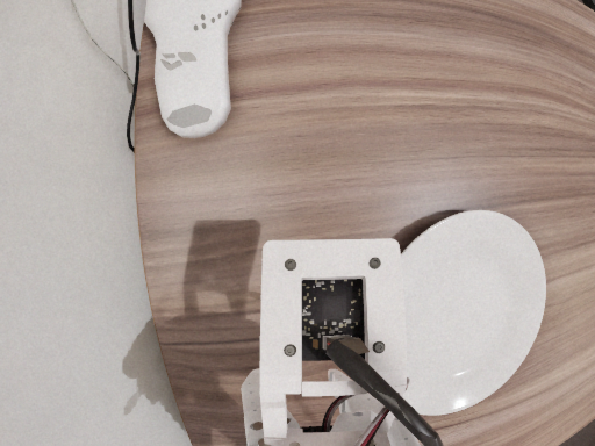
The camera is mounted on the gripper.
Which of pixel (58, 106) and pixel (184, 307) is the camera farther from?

pixel (184, 307)

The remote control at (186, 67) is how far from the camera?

178 mm.

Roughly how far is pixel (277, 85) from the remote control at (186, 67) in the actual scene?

69 mm

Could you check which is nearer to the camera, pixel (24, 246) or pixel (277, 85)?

Looks like pixel (24, 246).

